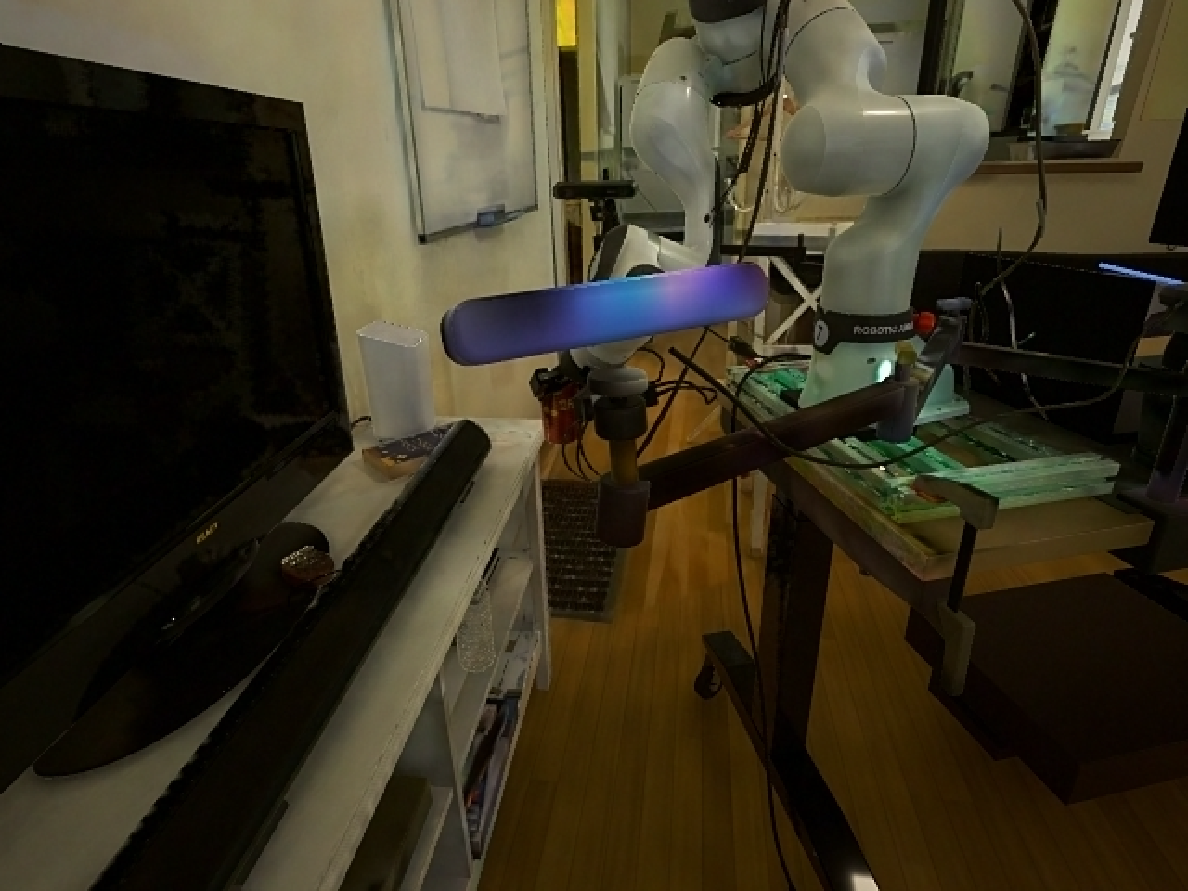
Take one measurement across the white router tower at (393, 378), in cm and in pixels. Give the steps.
Real size ≈ 11.6 cm
Edges: (365, 383), (430, 373)
Size in pixels = √((430 − 365)² + (383 − 373)²) = 66 px
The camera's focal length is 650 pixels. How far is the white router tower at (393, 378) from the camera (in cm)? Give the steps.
Depth = focal length × real size ÷ size in pixels = 650 × 11.6 ÷ 66 = 114.2 cm
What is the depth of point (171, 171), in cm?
65.1
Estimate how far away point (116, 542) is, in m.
0.60
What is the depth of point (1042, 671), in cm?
120.8
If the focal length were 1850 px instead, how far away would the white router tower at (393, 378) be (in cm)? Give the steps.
Depth = focal length × real size ÷ size in pixels = 1850 × 11.6 ÷ 66 = 325.2 cm
